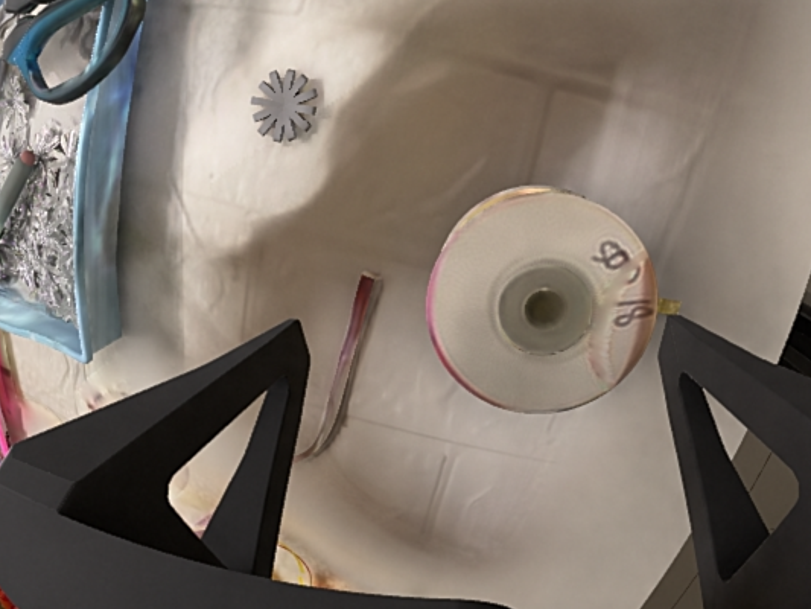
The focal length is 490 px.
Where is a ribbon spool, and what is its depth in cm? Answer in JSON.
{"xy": [518, 280], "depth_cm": 14.0}
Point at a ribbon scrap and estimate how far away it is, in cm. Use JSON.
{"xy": [341, 370], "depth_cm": 20.3}
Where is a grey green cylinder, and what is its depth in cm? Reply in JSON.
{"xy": [2, 207], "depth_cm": 16.8}
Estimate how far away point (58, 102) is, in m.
0.150
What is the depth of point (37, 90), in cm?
14.4
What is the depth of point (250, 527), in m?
0.083
